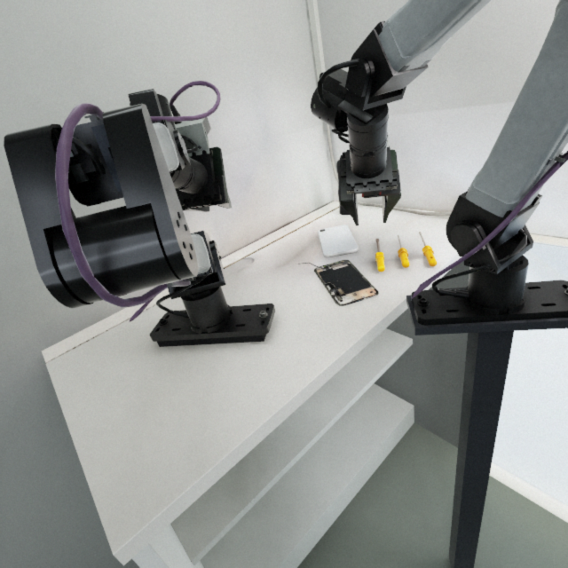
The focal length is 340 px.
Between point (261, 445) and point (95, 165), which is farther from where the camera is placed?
point (261, 445)

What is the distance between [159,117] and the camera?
1.335 feet

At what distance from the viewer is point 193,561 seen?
25.21 inches

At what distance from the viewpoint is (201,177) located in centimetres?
57.1

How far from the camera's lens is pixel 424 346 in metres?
1.004

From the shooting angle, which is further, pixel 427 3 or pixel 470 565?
pixel 470 565

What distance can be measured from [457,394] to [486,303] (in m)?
0.693

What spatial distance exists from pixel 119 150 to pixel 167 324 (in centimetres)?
38.4

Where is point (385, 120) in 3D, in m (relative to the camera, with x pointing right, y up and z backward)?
(0.141, 0.228, -0.470)

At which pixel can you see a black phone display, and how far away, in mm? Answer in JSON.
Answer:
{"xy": [327, 273], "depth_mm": 645}

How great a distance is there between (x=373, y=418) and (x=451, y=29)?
1.093m

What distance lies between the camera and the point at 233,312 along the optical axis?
1.810 feet

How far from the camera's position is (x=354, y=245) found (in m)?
0.716

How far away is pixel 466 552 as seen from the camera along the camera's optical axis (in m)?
0.757

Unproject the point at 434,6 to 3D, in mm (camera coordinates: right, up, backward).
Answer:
(151, 279, -340)

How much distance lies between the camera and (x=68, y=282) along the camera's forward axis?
0.732ft

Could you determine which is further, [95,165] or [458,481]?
[458,481]

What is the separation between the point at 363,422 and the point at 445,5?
111.4cm
